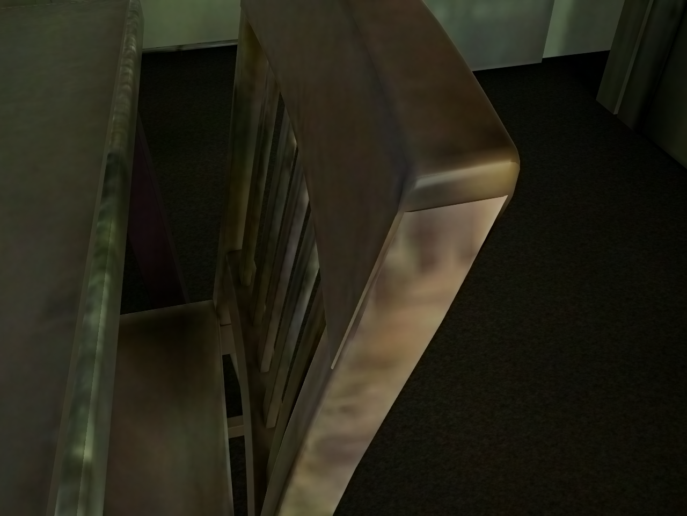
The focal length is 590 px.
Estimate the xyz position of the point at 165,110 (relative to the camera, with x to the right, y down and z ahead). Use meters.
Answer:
(-0.625, -0.516, 2.063)

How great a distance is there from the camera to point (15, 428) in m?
0.260

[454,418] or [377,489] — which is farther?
[454,418]

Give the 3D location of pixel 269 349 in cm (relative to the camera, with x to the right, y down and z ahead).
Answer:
(-6.5, 8.1, 51.7)

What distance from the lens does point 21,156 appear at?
428 mm

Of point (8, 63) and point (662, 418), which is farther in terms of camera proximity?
point (662, 418)

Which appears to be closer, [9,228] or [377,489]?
[9,228]

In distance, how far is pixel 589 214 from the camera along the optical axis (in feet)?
5.219

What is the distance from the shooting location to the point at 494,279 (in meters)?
1.410

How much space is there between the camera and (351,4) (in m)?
0.263

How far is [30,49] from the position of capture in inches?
22.62

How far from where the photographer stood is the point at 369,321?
0.209 m

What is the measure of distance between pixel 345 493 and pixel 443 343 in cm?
39.4

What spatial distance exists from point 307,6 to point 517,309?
111.5 centimetres

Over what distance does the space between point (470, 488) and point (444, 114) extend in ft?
3.157

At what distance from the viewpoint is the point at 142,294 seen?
138.9cm

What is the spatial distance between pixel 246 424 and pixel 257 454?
0.062 meters
